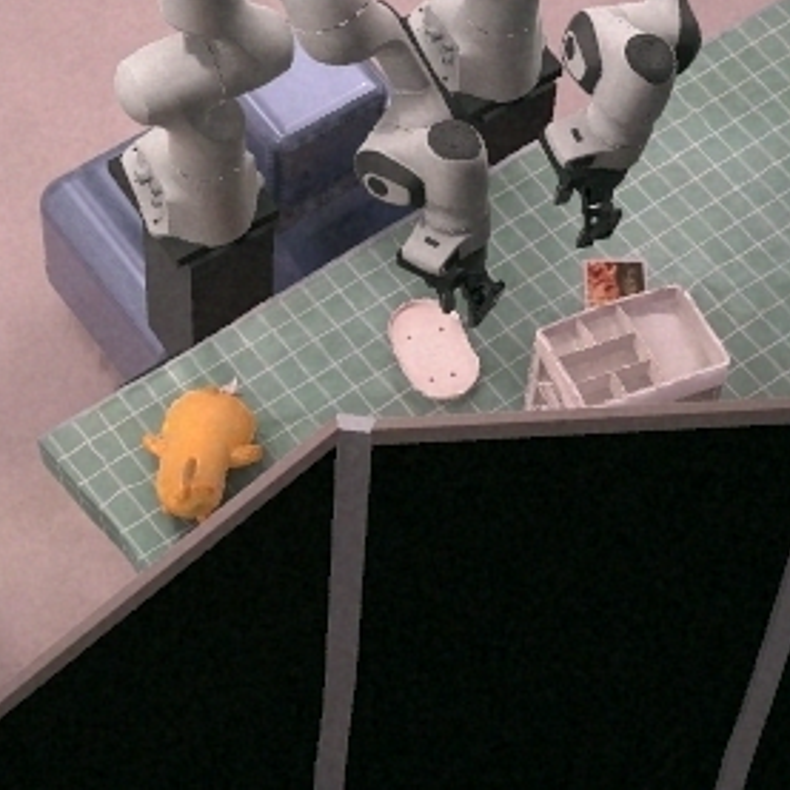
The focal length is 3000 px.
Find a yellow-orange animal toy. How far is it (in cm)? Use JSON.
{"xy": [215, 437], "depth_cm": 403.0}
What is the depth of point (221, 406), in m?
4.044
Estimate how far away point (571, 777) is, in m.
3.714
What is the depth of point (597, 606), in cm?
333.8
